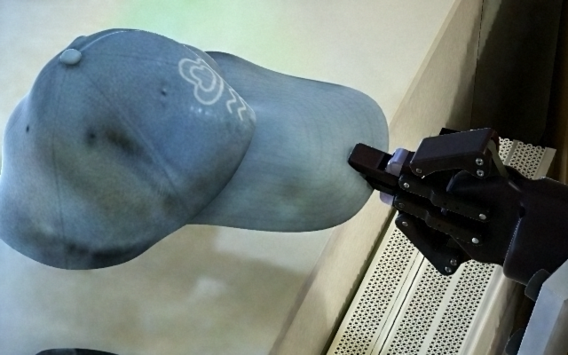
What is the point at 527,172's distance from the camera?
5.904 ft

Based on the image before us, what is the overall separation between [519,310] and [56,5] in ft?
1.763

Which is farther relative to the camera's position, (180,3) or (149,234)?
(180,3)

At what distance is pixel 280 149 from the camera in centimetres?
131.2

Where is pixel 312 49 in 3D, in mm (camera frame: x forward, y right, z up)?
(1667, 25, 112)

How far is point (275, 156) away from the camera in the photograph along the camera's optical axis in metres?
1.308

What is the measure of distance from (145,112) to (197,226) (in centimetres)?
20.2

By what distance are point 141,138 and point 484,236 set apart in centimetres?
24.6

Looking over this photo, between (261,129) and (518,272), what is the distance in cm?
20.2

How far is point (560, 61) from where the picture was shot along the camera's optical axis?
213.5 cm

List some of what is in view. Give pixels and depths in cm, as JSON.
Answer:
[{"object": "light blue cap", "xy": [232, 142], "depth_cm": 130.9}]

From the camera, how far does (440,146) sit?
1301 millimetres

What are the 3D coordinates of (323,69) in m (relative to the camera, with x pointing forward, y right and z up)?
(1.648, 0.034, 0.093)

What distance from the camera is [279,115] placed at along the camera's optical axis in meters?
1.346

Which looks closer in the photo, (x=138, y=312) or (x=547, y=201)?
(x=547, y=201)

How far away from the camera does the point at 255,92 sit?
54.40 inches

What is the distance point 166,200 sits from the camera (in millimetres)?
1309

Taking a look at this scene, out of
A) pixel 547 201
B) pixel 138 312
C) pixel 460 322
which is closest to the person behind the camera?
pixel 547 201
